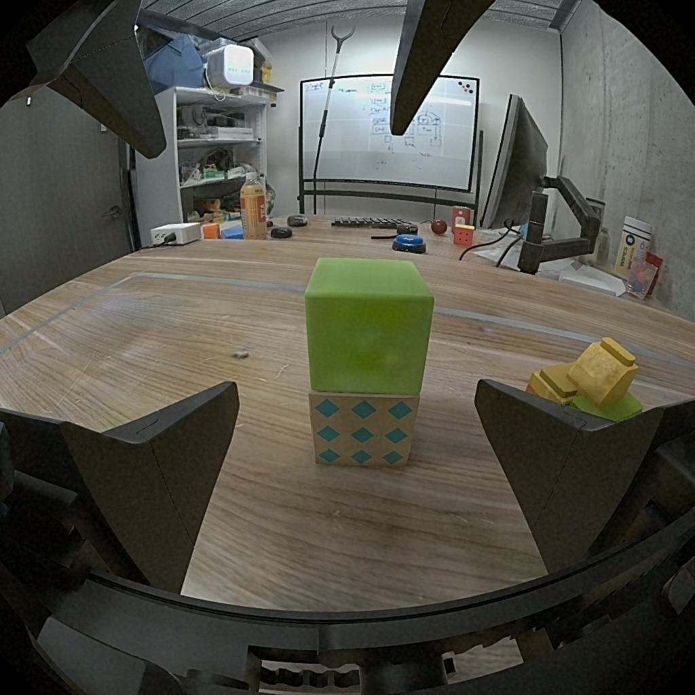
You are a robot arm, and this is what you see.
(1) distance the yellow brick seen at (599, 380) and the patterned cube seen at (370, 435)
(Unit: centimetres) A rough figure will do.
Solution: Approx. 14 centimetres
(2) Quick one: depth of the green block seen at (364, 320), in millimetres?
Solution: Approx. 133 millimetres
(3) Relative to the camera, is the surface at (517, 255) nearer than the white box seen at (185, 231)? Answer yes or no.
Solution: No
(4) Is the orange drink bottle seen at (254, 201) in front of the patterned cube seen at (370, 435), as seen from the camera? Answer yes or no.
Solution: No
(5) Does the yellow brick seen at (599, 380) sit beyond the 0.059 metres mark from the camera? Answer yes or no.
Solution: Yes
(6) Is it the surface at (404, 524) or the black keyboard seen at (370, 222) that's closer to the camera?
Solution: The surface at (404, 524)
